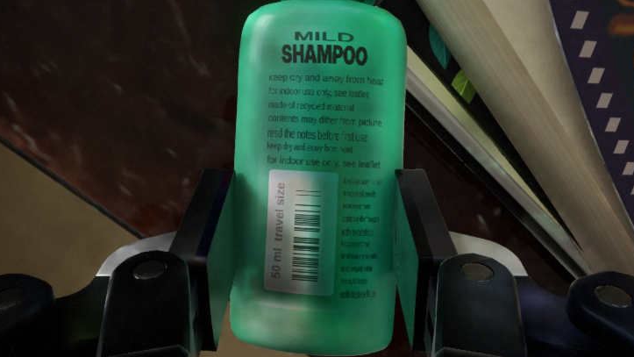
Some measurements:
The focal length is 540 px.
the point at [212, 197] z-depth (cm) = 11
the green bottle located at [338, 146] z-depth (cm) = 12
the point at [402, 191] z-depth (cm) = 11
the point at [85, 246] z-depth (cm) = 49
